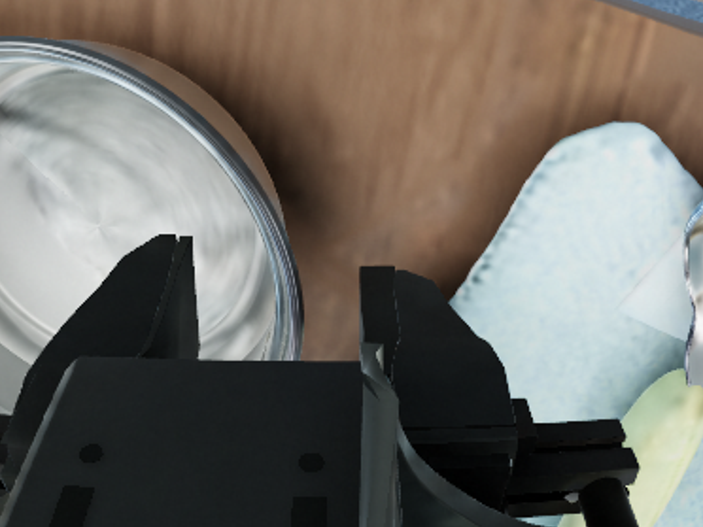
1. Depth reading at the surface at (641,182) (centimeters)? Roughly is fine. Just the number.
13
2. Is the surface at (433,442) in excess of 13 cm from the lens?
Nope
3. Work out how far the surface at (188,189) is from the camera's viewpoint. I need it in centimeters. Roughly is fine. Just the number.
15
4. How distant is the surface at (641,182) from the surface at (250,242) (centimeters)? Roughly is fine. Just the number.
8
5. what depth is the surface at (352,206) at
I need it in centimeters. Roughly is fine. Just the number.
15
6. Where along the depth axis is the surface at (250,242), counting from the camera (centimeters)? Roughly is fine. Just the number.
15
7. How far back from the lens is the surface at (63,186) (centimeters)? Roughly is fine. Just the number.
15
